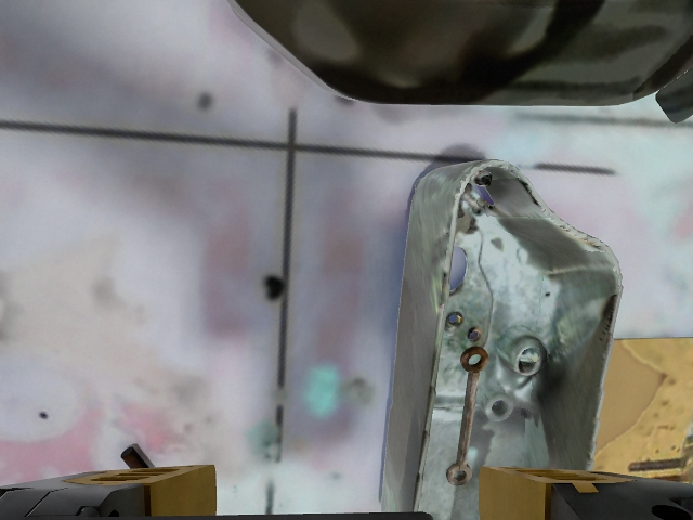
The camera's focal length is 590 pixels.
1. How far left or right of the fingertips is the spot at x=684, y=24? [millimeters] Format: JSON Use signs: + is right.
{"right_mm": 143}
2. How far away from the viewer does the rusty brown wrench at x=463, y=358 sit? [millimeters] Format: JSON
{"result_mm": 332}
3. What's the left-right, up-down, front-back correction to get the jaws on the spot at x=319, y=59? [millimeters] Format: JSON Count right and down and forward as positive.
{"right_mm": -11, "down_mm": -141, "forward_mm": 81}
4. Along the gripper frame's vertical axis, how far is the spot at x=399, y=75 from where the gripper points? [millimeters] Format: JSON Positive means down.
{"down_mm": -135}
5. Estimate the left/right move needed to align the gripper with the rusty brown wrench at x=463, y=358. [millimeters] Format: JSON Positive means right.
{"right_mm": 65}
